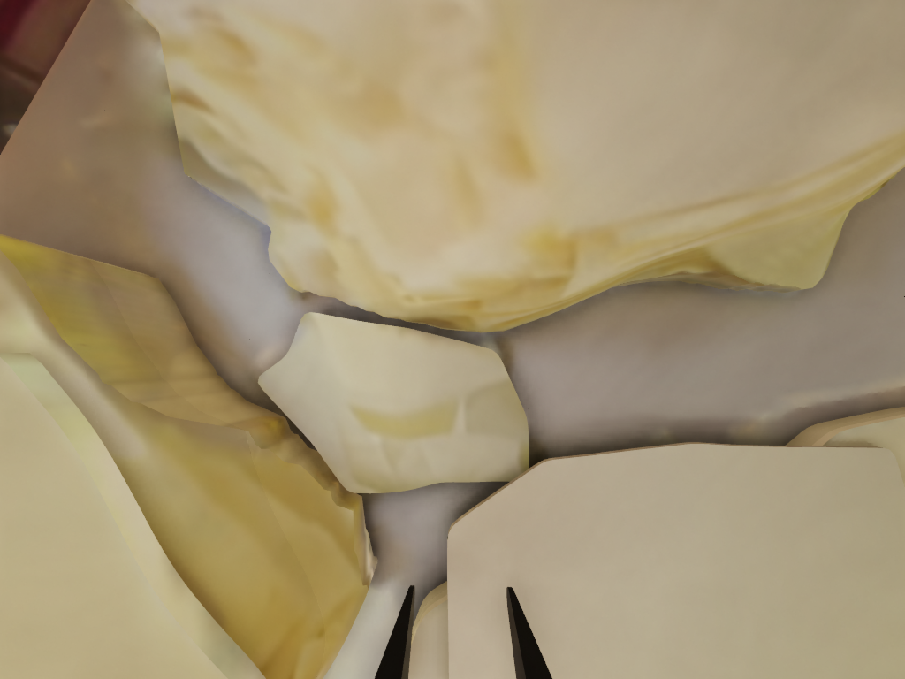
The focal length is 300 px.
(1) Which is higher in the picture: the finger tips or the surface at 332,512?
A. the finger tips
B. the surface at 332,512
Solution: B
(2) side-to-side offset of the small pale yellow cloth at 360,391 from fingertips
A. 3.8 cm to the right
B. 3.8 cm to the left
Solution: B
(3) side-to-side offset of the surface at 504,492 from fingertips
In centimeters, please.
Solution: 1.6 cm to the right
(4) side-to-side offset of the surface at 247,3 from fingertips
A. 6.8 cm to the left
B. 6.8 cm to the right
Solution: A
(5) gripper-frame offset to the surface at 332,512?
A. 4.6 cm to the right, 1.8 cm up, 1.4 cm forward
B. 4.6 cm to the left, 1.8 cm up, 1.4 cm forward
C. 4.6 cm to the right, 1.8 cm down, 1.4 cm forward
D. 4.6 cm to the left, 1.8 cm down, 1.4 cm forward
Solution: B
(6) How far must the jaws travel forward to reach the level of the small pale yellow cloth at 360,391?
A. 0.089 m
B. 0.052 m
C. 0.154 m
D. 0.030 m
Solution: D
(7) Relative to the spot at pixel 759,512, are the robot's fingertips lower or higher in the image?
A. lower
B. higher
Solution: A
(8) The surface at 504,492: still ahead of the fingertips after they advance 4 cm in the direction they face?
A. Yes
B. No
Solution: B
